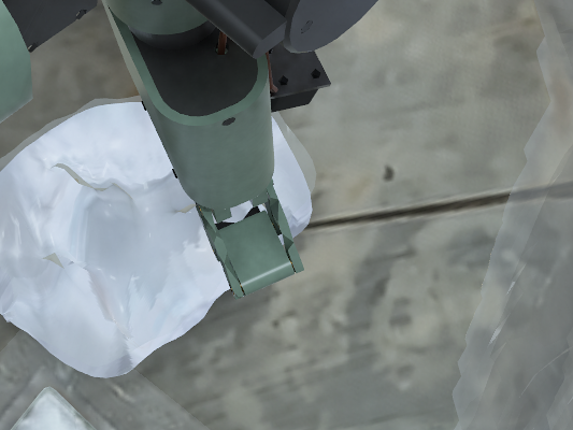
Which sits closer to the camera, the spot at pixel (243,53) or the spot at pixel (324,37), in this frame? The spot at pixel (324,37)
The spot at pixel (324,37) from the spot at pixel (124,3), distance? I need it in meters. 0.121 metres
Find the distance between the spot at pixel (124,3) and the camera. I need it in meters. 0.511 metres
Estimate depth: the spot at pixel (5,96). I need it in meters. 0.365 metres
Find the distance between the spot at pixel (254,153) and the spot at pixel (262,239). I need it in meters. 0.094 metres
